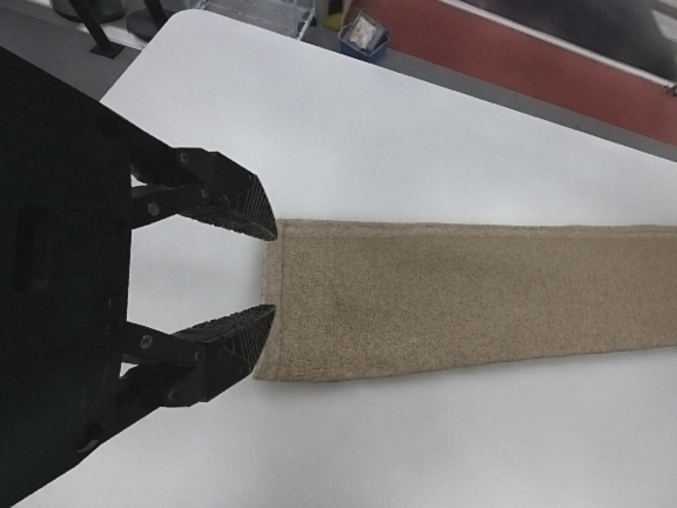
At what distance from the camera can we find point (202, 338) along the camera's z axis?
13.0 centimetres

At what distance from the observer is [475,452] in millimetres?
238

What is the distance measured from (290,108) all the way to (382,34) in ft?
5.658

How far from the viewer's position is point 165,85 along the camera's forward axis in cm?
37.7

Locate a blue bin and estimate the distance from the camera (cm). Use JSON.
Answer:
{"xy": [379, 53], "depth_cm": 166.2}

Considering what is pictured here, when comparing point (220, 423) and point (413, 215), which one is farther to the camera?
point (413, 215)

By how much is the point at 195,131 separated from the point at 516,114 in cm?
47.7

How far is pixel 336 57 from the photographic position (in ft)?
1.415

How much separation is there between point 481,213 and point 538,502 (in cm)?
30.3

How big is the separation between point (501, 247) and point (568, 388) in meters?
0.168

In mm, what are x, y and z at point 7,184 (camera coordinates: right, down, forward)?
(-55, -12, 58)

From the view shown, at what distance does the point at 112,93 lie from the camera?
36.5 centimetres

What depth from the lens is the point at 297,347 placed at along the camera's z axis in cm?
24.5

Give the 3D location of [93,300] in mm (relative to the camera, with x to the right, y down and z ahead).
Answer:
(-52, 10, 70)

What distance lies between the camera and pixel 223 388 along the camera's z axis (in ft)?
0.438

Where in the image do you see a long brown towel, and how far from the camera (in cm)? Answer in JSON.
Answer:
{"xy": [329, 309], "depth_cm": 27.4}

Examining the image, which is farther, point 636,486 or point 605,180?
point 605,180

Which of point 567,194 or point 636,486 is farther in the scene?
point 567,194

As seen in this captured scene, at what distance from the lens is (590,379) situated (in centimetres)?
26.6
